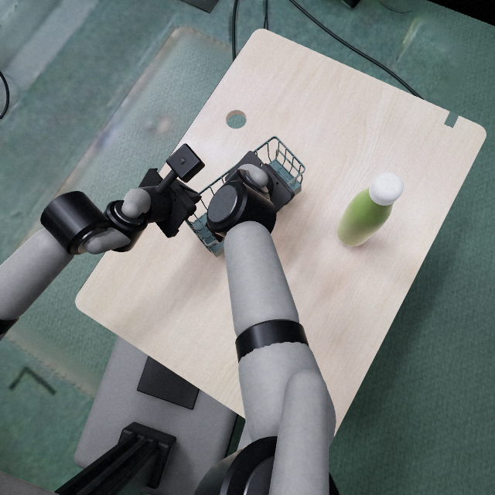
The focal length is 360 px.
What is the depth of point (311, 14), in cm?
171.3
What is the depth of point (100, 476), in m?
0.791
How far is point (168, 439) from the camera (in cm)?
111.6
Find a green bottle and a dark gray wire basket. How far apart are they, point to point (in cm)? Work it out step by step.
Green bottle: at (352, 221), depth ≈ 62.9 cm
Dark gray wire basket: at (286, 175), depth ≈ 73.4 cm
Gap across the image ≈ 14.4 cm
Depth gap = 73.4 − 62.9 = 10.5 cm
Total distance = √(gap across the image² + depth gap²) = √(14.4² + 10.5²) = 17.8 cm
